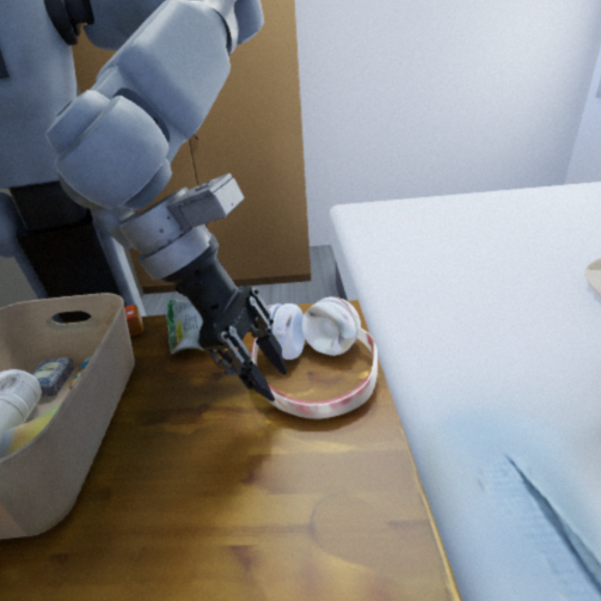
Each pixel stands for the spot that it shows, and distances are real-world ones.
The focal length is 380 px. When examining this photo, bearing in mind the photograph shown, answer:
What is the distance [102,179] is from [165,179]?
0.059m

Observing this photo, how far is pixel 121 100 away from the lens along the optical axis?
300 millimetres

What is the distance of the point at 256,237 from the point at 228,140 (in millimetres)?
545

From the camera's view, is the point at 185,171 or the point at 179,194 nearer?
the point at 179,194

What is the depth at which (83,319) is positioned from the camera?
942 mm

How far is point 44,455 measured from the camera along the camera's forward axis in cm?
34.2

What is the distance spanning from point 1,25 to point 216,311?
66.3cm

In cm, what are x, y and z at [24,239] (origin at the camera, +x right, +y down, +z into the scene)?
(-59.2, -13.2, 76.9)

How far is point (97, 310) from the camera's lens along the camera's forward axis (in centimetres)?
56.6

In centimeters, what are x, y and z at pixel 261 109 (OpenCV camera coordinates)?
(-20.7, -95.4, 183.3)

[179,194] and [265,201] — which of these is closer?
[179,194]

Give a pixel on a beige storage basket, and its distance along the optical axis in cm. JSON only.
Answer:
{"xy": [16, 478], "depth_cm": 32.7}

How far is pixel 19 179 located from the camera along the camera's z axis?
0.706 m

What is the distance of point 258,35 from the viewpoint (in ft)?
5.494

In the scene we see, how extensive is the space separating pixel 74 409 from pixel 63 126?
0.275 m

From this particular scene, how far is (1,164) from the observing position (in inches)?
26.88

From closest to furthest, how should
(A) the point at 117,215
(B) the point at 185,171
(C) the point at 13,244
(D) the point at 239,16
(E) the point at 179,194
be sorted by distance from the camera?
(E) the point at 179,194 → (A) the point at 117,215 → (D) the point at 239,16 → (C) the point at 13,244 → (B) the point at 185,171

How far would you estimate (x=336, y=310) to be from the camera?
1.841 feet
